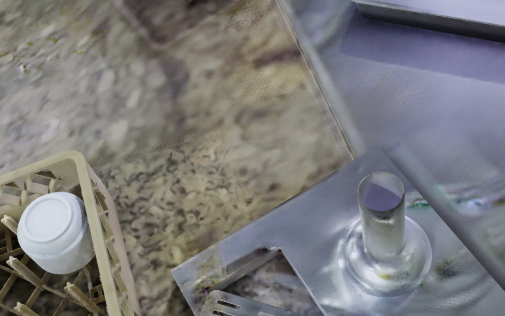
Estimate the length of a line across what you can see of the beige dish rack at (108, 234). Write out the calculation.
Actual size ≈ 17.7 cm
Opposite edges: (71, 150), (71, 301)
Apparent size = 301 - 150 = 151 px
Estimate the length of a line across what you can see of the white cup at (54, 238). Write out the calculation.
Actual size ≈ 9.2 cm
Opposite edges: (45, 194), (62, 273)
Apparent size = sqrt((62 - 45)^2 + (273 - 194)^2) = 81 px
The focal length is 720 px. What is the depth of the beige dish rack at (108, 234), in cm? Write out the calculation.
Depth = focal length * actual size / apparent size = 720 * 17.7 / 151 = 84.4 cm
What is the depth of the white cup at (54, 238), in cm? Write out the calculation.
Depth = focal length * actual size / apparent size = 720 * 9.2 / 81 = 81.8 cm
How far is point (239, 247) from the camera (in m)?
0.812
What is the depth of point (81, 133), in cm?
98.5
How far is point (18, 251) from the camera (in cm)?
87.7
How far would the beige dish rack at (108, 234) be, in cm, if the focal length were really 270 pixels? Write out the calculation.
Depth = focal length * actual size / apparent size = 270 * 17.7 / 151 = 31.6 cm
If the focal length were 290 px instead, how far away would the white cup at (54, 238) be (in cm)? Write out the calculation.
Depth = focal length * actual size / apparent size = 290 * 9.2 / 81 = 32.9 cm
